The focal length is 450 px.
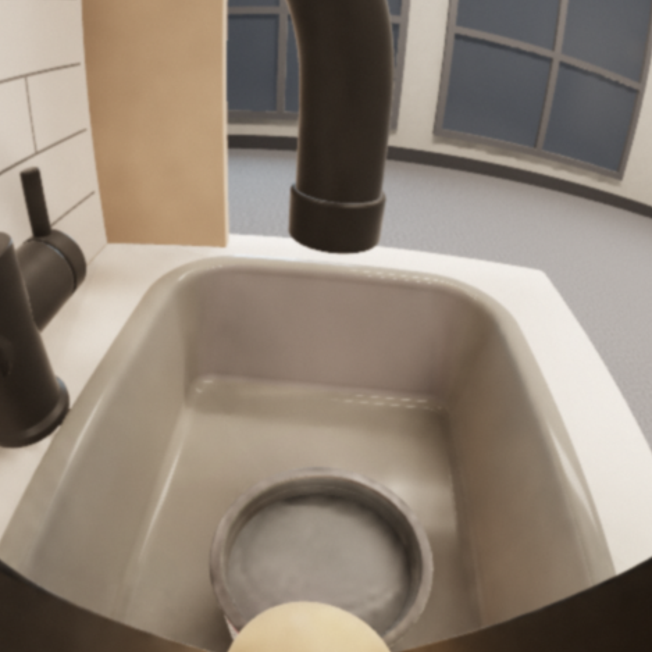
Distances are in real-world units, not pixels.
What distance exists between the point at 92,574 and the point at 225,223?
186 millimetres

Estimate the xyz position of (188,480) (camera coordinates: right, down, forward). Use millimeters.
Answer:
(-63, 71, 192)

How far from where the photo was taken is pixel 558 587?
112 millimetres

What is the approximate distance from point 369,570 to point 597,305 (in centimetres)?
183.4

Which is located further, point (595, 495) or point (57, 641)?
point (595, 495)

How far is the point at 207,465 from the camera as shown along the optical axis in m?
0.201

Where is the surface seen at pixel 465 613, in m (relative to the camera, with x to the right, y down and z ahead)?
(0.059, 0.114, 0.151)

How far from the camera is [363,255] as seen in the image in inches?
10.00

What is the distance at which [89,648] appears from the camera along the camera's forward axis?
0.017 meters

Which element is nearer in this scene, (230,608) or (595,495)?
(230,608)

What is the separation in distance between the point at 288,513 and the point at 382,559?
34 millimetres

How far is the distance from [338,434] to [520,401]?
3.75 inches

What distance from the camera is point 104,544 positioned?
0.132m

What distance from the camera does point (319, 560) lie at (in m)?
0.124

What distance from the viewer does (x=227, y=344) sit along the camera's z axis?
23.9 cm

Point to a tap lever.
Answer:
[35, 218]

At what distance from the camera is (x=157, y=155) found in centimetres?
21.6

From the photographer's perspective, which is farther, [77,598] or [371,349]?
[371,349]
